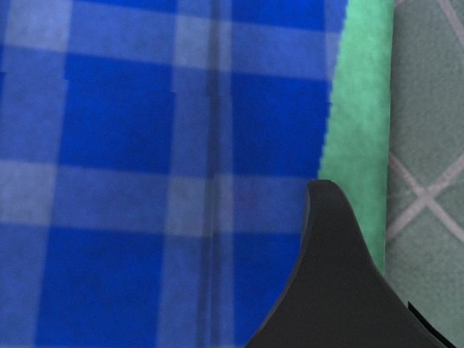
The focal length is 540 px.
### In the image from the wrist camera, what shift lines the gripper up on the spot at pixel x=347, y=120 in m? Just the number. Use signs: + is right and down.
-0.01, -0.01

### Looking at the gripper, is the spot at pixel x=417, y=107 off to its left or its right?
right

### Determine the lateral and vertical displacement of the end effector required to align it with the spot at pixel x=357, y=119 in the gripper's frame. Report lengths in m. Just the number. Count right and down as positive.
-0.01, -0.01

### how much further does the gripper need to advance to be level with the spot at pixel x=357, y=119
Report lengths in m. Just the number.
0.03

### Find how much the spot at pixel x=417, y=107 is above or below the end effector axis, per the wrist camera. Report lengths in m. Just the number. Positive means down.
-0.01

